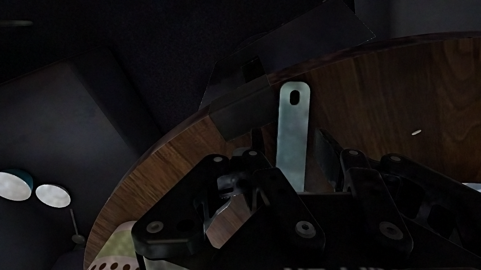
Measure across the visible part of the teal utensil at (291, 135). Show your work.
Physical size ≈ 2.2 cm
Endpoints: (276, 135), (307, 136)
Size in pixels = √((307 - 276)² + (136 - 135)²) = 31 px
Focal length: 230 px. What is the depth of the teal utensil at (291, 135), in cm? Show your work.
Depth = focal length · physical size / size in pixels = 230 · 2.2 / 31 = 16.3 cm
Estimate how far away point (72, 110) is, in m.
0.939
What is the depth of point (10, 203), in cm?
113.9
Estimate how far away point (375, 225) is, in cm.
7.1
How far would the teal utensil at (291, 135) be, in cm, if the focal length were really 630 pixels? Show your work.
Depth = focal length · physical size / size in pixels = 630 · 2.2 / 31 = 44.7 cm
